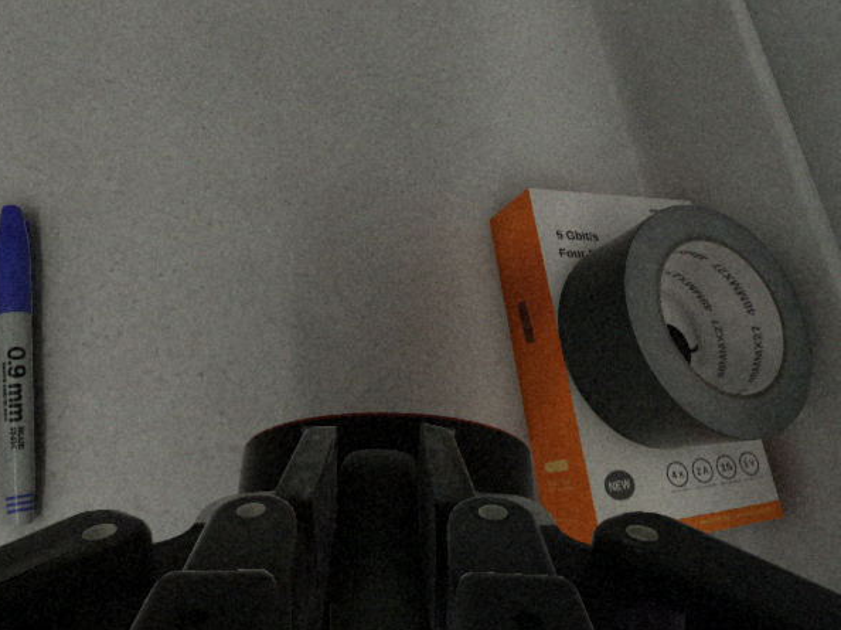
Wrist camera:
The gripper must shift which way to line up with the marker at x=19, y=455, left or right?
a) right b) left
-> b
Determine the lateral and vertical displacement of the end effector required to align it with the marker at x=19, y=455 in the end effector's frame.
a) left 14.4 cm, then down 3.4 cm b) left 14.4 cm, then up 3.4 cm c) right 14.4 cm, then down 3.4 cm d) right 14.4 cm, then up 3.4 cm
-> a
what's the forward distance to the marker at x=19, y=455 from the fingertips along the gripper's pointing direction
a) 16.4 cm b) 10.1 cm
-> b
